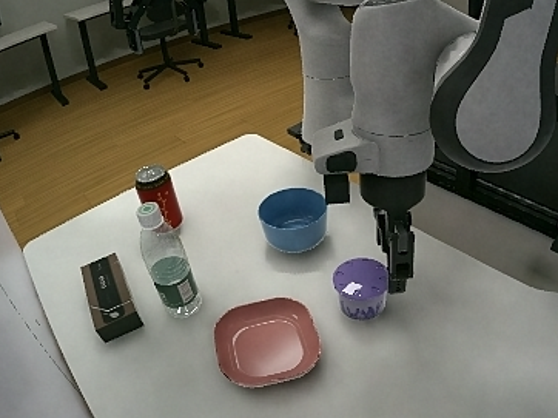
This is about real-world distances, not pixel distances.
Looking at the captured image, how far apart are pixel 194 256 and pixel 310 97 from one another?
14.76 inches

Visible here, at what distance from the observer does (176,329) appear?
0.621 metres

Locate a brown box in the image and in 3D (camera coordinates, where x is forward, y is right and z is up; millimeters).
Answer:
(110, 292), at (647, -258, -127)

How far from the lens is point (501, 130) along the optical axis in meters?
0.288

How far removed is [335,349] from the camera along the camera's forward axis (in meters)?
0.559

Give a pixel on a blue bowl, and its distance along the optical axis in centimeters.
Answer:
(304, 209), 77.9 centimeters

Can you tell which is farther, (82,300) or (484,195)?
(484,195)

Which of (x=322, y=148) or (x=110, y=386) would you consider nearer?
(x=322, y=148)

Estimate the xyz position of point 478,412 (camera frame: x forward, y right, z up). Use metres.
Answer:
(0.447, 0.221, -0.240)

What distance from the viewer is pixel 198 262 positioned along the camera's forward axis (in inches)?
28.76

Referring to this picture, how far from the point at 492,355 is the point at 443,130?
1.120ft

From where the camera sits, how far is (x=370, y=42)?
0.371 meters

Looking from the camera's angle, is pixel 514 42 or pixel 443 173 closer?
pixel 514 42

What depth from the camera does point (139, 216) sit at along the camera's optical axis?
544mm

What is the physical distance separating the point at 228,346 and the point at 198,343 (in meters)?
0.048

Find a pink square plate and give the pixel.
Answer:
(248, 337)

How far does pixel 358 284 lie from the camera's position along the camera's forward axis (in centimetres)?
57.1

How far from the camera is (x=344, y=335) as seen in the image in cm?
57.5

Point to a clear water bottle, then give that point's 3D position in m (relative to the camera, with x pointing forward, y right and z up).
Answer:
(161,256), at (0.563, -0.151, -0.061)

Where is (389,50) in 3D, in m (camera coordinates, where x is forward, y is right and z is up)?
(0.366, 0.094, 0.138)

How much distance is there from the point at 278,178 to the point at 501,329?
52.6 centimetres
